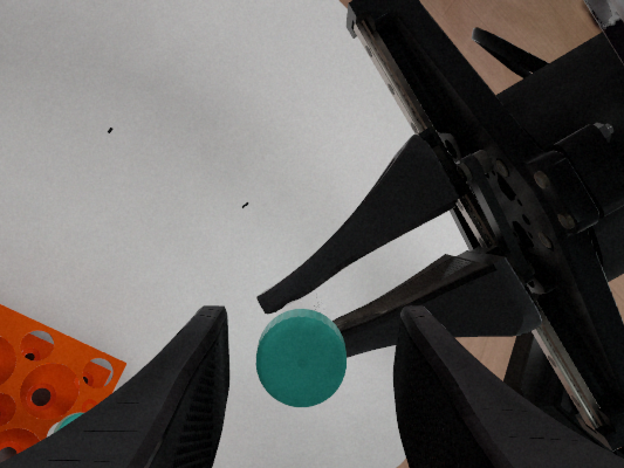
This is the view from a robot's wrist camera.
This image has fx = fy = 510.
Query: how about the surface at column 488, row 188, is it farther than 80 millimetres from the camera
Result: Yes
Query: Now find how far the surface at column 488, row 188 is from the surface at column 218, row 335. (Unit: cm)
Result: 8.9 centimetres
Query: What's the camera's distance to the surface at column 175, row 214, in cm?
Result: 41.0 centimetres
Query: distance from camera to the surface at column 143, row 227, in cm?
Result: 39.2 centimetres
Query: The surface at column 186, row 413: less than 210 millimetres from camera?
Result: Yes
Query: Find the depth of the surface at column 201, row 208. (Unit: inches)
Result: 16.7 inches
